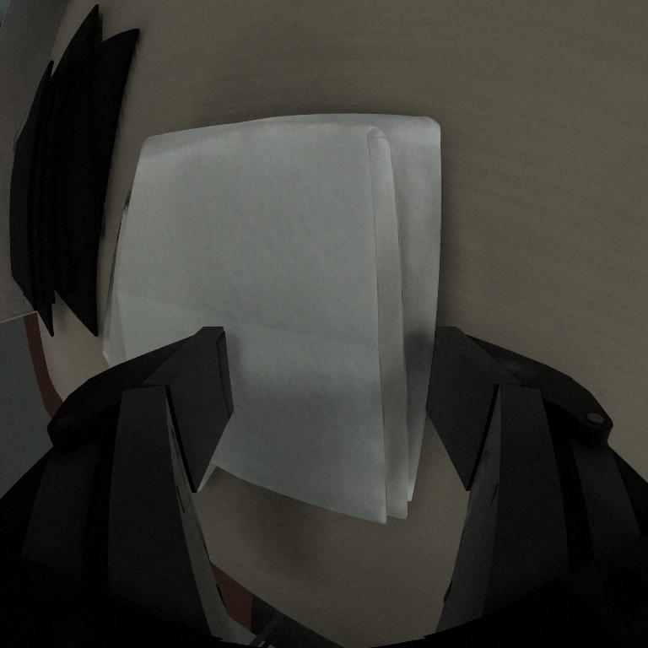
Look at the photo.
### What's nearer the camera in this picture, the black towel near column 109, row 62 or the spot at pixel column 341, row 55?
The spot at pixel column 341, row 55

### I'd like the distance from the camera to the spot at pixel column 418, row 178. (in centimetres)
Roughly 10.7 centimetres

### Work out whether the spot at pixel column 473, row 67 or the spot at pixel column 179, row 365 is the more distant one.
The spot at pixel column 473, row 67

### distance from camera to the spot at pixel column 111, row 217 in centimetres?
Roughly 23.2 centimetres

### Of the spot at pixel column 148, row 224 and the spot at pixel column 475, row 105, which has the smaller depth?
The spot at pixel column 475, row 105

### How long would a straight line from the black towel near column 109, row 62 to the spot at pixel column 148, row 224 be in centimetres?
Roughly 21.2 centimetres

